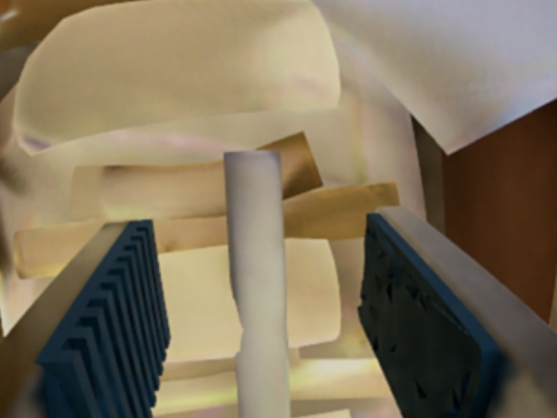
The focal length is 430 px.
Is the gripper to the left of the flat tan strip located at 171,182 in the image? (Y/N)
N
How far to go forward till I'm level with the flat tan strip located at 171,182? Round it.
0.05 m
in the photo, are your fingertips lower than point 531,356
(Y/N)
N
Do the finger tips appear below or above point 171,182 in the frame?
below
